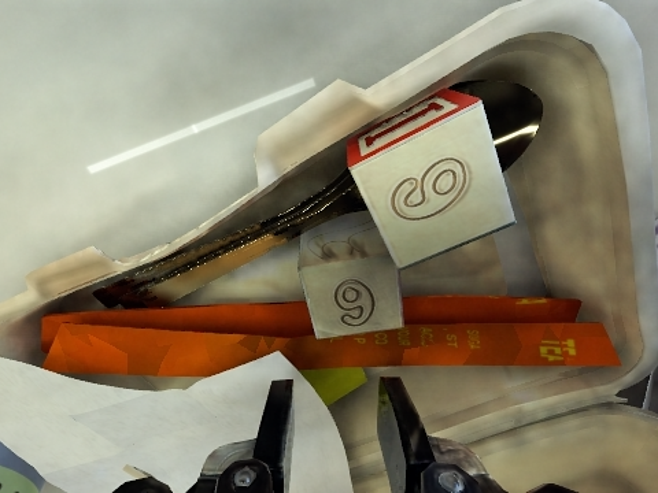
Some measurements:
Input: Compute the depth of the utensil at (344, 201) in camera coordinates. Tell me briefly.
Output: 11.2 centimetres.
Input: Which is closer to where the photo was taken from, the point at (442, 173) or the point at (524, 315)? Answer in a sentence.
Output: The point at (442, 173) is in front.
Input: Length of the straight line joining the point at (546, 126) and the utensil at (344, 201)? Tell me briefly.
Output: Just about 6.3 centimetres.
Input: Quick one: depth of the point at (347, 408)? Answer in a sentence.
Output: I'd say 17.4 centimetres.
